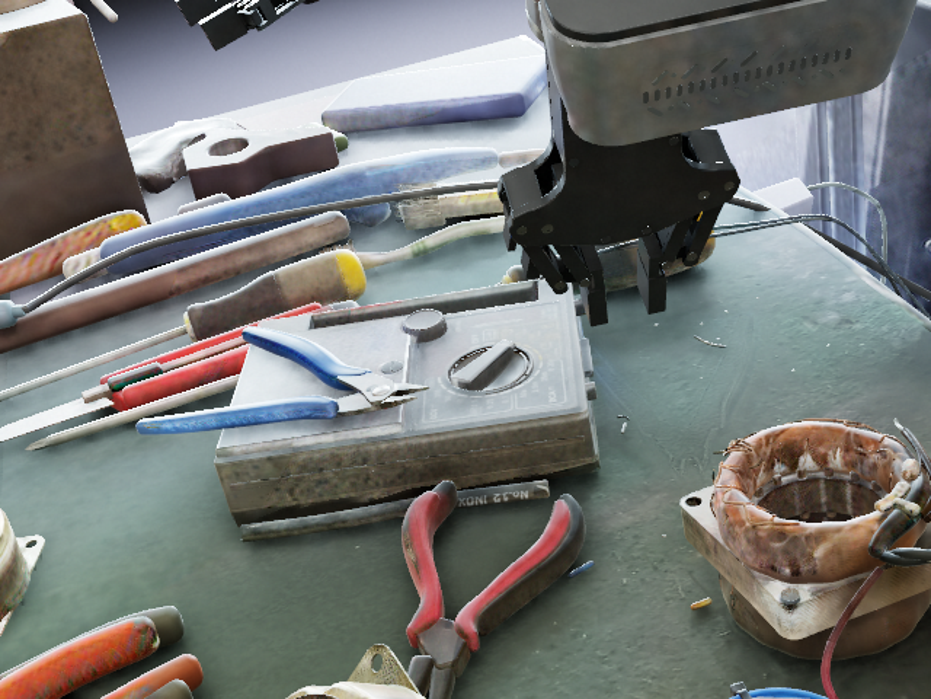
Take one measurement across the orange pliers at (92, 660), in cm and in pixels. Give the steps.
Real span ≈ 1.7 cm
Edge pixels: (80, 635), (100, 677)
Apparent span = sqrt((100 - 80)^2 + (677 - 635)^2) = 47 px
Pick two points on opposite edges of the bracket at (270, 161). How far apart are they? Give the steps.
Real span ≈ 10.5 cm
Edge pixels: (186, 165), (338, 159)
Apparent span = sqrt((338 - 186)^2 + (165 - 159)^2) = 152 px
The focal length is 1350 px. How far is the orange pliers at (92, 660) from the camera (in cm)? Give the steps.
Depth = focal length * real span / apparent span = 1350 * 1.7 / 47 = 48.8 cm
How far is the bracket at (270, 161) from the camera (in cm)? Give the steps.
Depth = focal length * real span / apparent span = 1350 * 10.5 / 152 = 93.3 cm
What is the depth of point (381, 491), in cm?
55.9
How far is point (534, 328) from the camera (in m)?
0.609
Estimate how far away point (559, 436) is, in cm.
54.6
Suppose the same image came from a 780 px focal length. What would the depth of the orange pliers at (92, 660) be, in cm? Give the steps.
Depth = focal length * real span / apparent span = 780 * 1.7 / 47 = 28.2 cm
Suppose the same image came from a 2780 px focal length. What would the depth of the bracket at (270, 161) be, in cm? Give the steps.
Depth = focal length * real span / apparent span = 2780 * 10.5 / 152 = 192.0 cm
